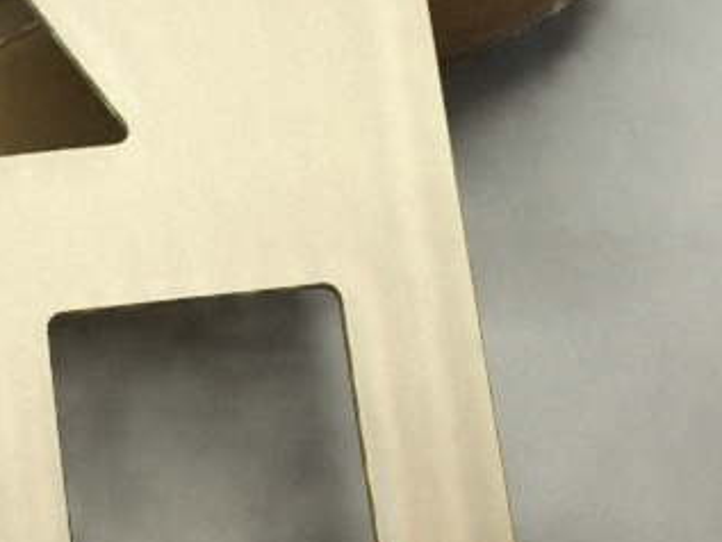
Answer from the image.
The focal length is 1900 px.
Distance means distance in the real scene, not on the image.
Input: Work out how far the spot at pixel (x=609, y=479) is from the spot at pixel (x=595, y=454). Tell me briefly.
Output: About 5 mm.
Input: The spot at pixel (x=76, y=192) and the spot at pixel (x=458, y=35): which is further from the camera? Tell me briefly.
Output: The spot at pixel (x=458, y=35), by depth.
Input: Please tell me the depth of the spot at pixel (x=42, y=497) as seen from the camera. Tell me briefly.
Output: Estimated at 217 mm.
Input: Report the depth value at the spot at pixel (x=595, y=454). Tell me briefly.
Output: 357 mm.
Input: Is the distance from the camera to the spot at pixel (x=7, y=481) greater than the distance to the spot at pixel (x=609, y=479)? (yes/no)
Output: No.
